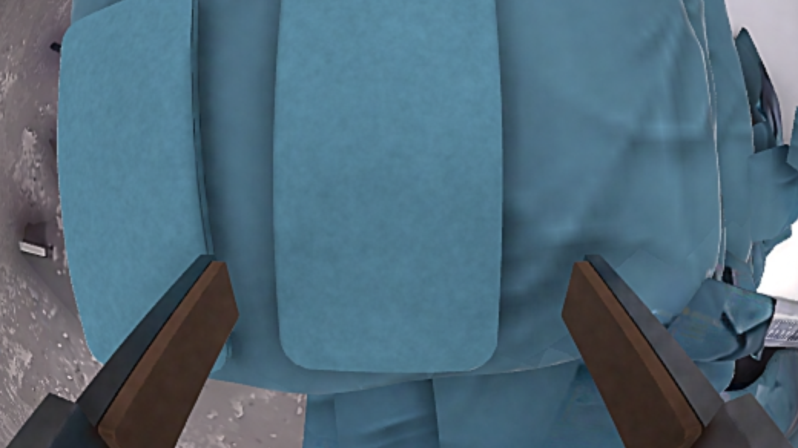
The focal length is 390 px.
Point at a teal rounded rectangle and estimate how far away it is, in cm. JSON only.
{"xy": [370, 121], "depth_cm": 9.4}
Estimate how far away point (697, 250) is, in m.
0.105
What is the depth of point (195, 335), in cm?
6.1
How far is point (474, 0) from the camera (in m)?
0.093
